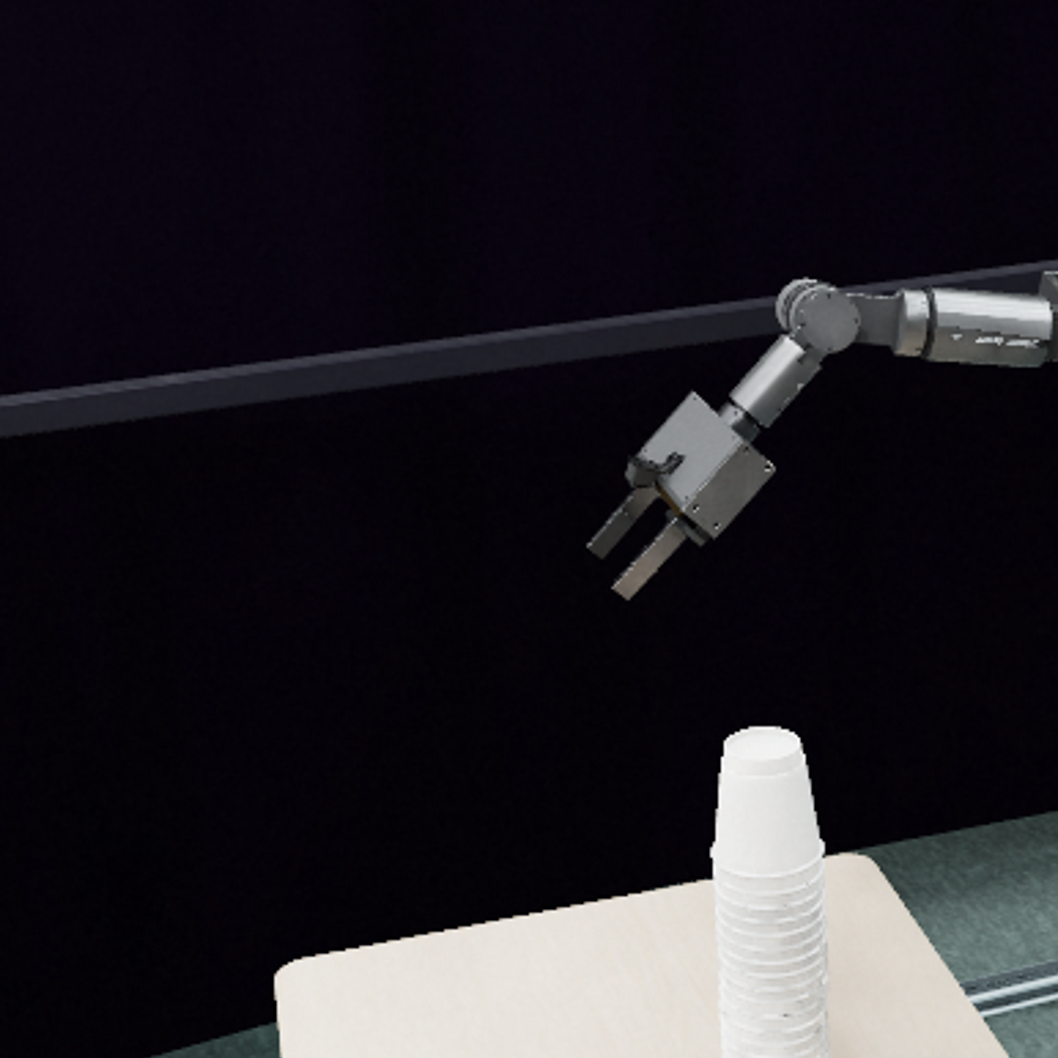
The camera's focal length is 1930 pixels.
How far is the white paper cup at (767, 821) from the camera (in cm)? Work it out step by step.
Real size ~ 11.8 cm
Edges: (767, 727), (767, 879)
Apparent size = 879 - 727 = 152 px
Distance from the camera = focal length * real size / apparent size = 1930 * 11.8 / 152 = 149.8 cm
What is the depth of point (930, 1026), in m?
1.672
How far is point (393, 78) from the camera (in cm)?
257.4
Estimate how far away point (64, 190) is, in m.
2.387
